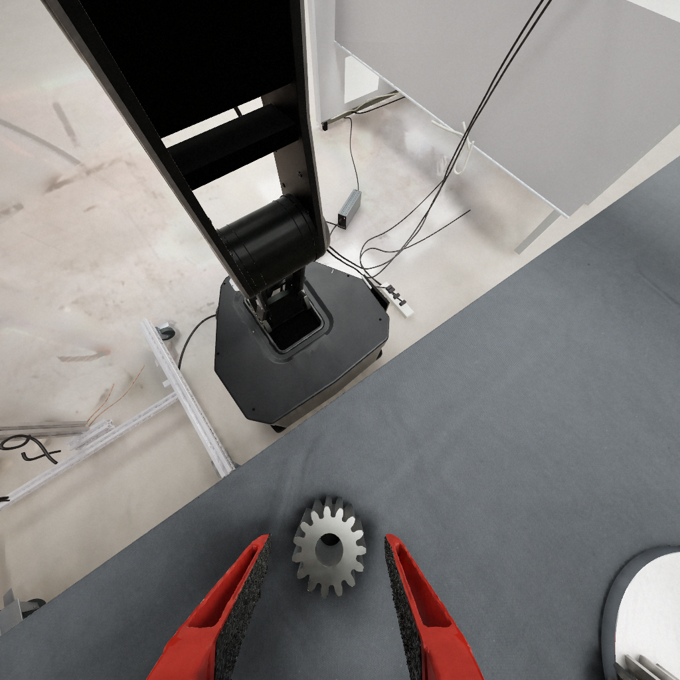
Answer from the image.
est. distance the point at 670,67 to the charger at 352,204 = 1082 millimetres.
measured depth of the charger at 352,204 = 1366 millimetres.
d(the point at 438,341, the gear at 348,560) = 162 millimetres.
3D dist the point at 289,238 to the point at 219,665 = 427 millimetres.
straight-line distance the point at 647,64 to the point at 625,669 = 1223 millimetres.
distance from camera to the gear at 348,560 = 134 millimetres.
